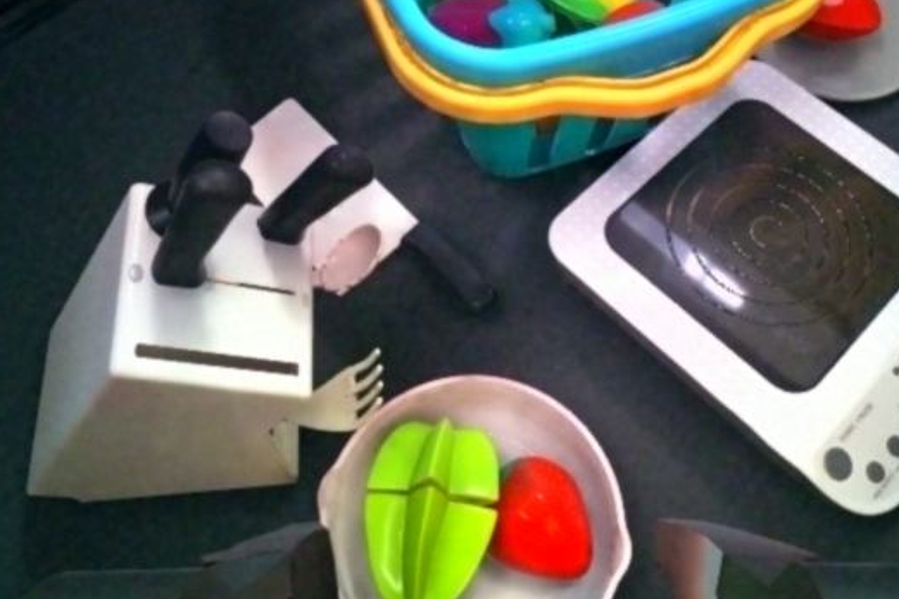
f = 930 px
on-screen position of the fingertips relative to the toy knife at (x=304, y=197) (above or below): Below.
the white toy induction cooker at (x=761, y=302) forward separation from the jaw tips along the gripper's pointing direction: 0.202 m.
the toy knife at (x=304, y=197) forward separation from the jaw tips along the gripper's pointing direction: 0.106 m.
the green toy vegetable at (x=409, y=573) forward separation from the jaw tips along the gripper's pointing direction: 0.138 m.
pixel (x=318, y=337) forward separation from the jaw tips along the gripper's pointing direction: 0.233 m.
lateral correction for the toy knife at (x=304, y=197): Left.
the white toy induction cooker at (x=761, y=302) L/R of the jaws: Right.
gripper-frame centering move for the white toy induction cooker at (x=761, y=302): Right: 0.113 m / up: 0.026 m.
